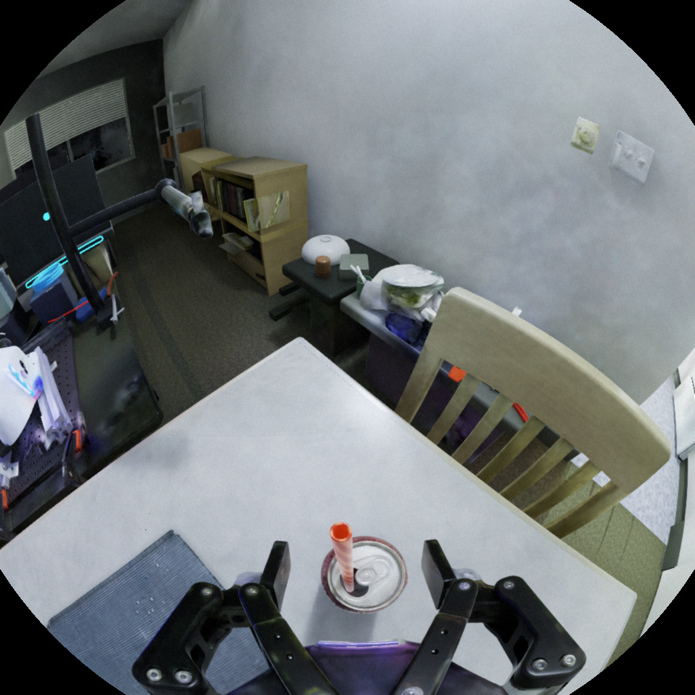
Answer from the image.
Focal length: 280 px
distance point (539, 441) to point (243, 501) (m): 1.381
Euclidean distance the chair located at (521, 360) to point (385, 358) (m): 0.815
3D dist the red straw located at (345, 560) to point (405, 535) (m): 0.205
camera-to-chair located at (521, 360) distance (m): 0.322
lens-to-point (307, 251) distance (m): 1.197
camera distance point (243, 501) minus the red straw located at (345, 560) (m): 0.176
